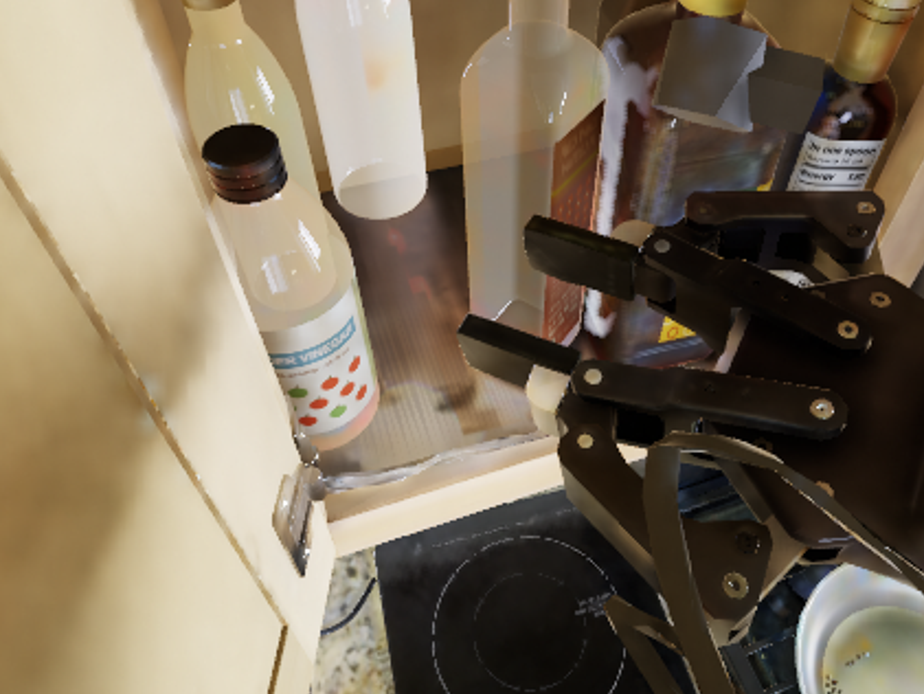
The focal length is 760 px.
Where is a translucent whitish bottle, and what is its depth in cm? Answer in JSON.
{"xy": [367, 113], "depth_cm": 47.8}
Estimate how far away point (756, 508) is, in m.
0.194
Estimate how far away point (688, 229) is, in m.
0.237
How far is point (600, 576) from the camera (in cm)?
83.7
